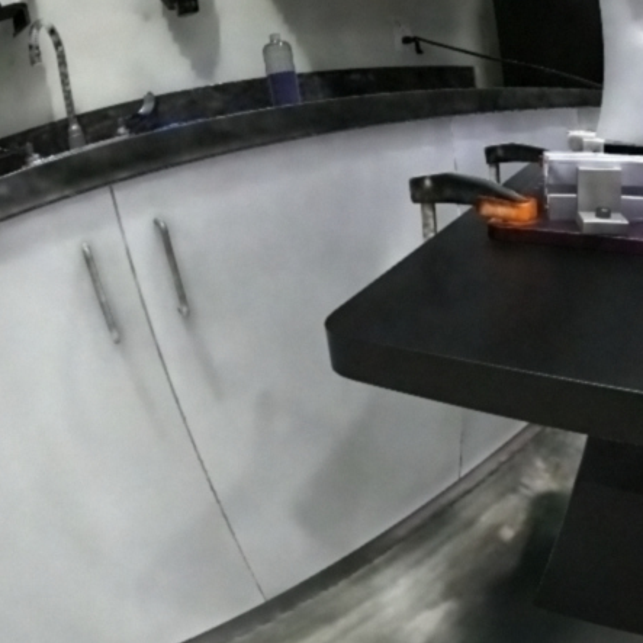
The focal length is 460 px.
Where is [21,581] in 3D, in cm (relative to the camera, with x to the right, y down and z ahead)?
(-40.7, 35.7, 45.4)

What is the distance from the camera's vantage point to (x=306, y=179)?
1.690 ft

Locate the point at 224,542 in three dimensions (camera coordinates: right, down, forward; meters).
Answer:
(-0.145, 0.332, 0.619)

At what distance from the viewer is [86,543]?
19.53 inches

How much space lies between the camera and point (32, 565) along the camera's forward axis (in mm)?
459

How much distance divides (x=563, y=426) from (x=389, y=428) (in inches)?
23.06

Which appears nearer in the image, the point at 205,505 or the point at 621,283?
the point at 621,283

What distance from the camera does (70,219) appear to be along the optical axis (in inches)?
15.34

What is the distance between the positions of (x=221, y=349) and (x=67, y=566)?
1.242 feet

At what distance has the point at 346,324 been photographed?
0.223m

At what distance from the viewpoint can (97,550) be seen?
508mm

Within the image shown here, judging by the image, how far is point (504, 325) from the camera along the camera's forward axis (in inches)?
7.73

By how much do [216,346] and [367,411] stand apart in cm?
27.9

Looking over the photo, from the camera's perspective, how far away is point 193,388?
519mm

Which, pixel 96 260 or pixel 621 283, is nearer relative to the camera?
pixel 621 283

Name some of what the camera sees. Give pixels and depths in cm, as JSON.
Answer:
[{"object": "cabinet door", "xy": [21, 465], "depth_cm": 42.5}, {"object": "faucet spout", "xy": [61, 54], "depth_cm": 69.7}, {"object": "clear bottle", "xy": [280, 84], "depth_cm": 87.6}]

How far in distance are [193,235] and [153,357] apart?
14.2 cm

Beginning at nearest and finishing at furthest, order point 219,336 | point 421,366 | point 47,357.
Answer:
point 421,366 < point 47,357 < point 219,336
